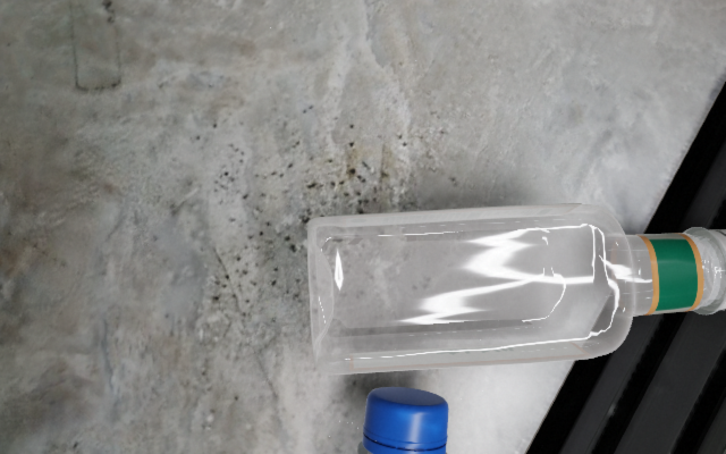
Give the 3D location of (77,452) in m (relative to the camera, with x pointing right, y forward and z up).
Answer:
(-0.115, 0.222, -0.091)

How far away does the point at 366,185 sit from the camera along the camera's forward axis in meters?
0.23

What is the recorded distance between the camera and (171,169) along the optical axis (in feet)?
0.75

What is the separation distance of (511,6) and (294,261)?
0.14m

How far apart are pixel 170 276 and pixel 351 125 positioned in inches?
3.84

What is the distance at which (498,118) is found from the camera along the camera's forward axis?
0.23m

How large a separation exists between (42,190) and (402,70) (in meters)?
0.16

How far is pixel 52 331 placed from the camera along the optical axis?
0.23 meters

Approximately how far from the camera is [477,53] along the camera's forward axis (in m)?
0.23

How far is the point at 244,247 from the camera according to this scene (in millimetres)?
228

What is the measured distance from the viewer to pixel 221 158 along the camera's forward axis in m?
0.23

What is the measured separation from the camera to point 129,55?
0.23 m

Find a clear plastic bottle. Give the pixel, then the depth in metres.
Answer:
(401, 286), 0.180 metres

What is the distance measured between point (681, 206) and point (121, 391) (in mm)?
247

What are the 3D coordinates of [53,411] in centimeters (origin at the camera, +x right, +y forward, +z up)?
(-12.5, 22.3, -7.4)
